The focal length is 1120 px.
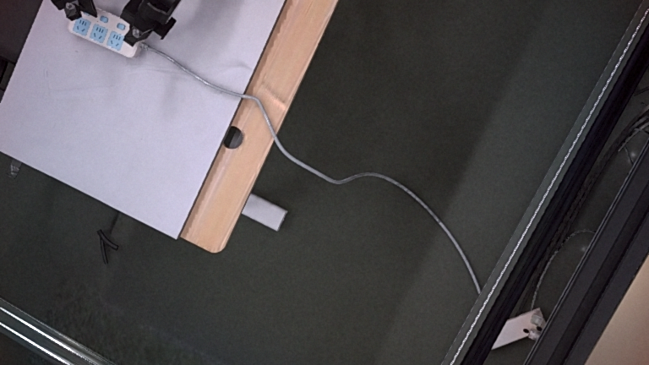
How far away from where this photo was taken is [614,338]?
86.52 inches

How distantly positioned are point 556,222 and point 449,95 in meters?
0.84

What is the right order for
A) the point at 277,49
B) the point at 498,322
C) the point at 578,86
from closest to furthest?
the point at 498,322
the point at 277,49
the point at 578,86

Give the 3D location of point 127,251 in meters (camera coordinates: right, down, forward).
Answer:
(-0.549, 0.192, 3.126)

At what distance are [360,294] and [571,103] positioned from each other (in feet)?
2.46

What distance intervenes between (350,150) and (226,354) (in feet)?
2.15

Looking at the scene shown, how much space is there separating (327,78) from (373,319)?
2.163 feet

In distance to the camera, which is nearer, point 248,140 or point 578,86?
point 248,140

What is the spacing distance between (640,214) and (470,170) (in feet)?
6.64

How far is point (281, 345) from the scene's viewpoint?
305.6cm

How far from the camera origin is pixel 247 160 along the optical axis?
2.42 m

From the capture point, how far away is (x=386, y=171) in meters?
2.99

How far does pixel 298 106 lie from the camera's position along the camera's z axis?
302.5cm

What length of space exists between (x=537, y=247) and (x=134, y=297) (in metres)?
1.35

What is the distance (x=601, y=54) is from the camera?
287.9 centimetres

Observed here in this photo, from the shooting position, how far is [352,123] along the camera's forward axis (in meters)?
3.00

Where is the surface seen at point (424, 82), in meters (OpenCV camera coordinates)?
(0.264, -0.264, 2.962)

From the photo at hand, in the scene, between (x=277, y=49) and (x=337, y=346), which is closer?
(x=277, y=49)

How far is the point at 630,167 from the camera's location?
113.21 inches

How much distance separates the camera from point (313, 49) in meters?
2.38

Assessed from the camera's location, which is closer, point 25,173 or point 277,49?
point 277,49

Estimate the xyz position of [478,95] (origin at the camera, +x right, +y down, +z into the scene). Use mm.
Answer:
(403, -227, 2938)

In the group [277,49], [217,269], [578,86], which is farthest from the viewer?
[217,269]
